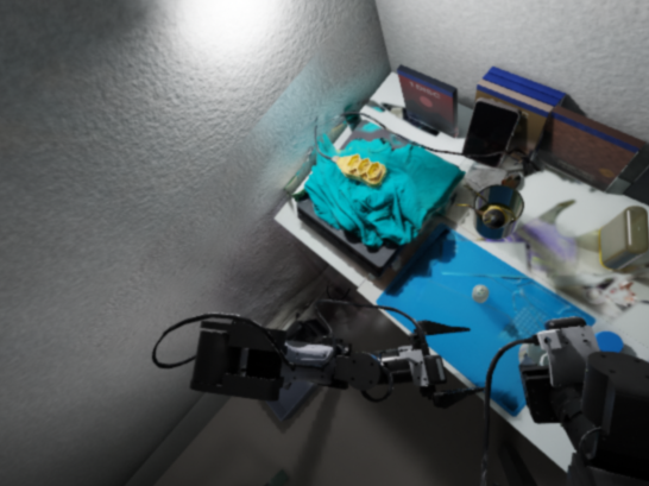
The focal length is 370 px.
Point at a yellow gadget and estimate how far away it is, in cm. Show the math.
Location: (370, 170)
Edge pixels: (332, 157), (383, 178)
Apparent size = √((383 − 332)² + (178 − 157)²) = 55 px
Actual size ≈ 12.2 cm
Distance = focal length × actual size ÷ apparent size = 370 × 12.2 ÷ 55 = 82.1 cm
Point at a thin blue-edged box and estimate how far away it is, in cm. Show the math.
Location: (517, 80)
Edge pixels: (492, 66), (563, 100)
Apparent size = √((563 − 492)² + (100 − 66)²) = 79 px
Actual size ≈ 13.6 cm
Distance = focal length × actual size ÷ apparent size = 370 × 13.6 ÷ 79 = 63.7 cm
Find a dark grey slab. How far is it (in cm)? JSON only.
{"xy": [367, 260], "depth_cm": 78.6}
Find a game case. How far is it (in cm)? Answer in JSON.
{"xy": [596, 153], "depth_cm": 63.1}
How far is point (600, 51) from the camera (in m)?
0.52
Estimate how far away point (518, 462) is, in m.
1.02
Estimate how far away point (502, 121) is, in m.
0.70
